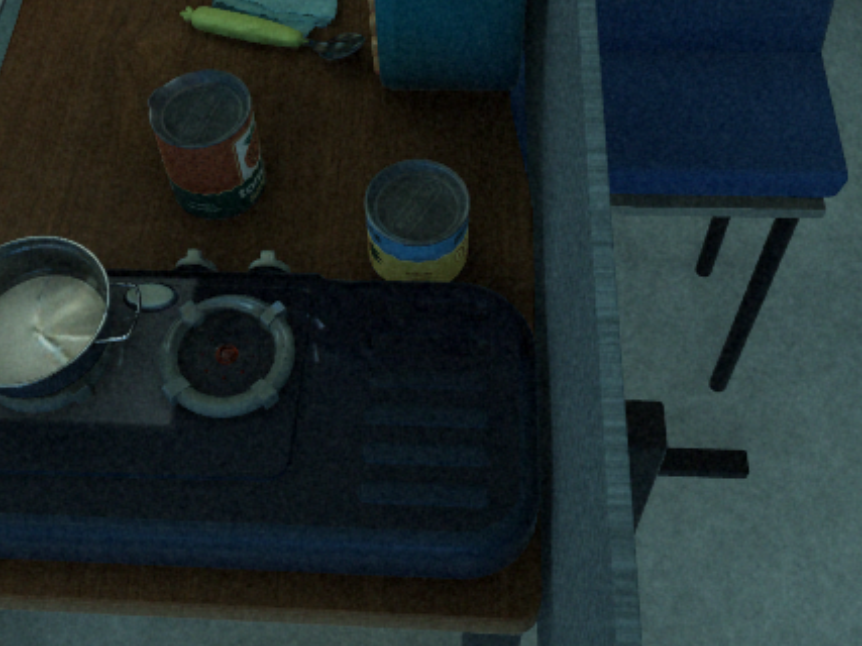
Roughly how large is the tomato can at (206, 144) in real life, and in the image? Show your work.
True size: about 10.4 cm
Endpoints: (192, 70), (222, 219)
Apparent size = sqrt((222 - 192)^2 + (219 - 70)^2) = 152 px
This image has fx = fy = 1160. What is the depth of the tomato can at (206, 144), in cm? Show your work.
Distance from the camera = focal length * true size / apparent size = 1160 * 10.4 / 152 = 79.4 cm
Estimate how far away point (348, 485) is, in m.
0.633
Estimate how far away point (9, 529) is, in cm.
63.4
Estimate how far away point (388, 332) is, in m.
0.687
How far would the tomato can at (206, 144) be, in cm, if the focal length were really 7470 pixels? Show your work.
Distance from the camera = focal length * true size / apparent size = 7470 * 10.4 / 152 = 511.1 cm
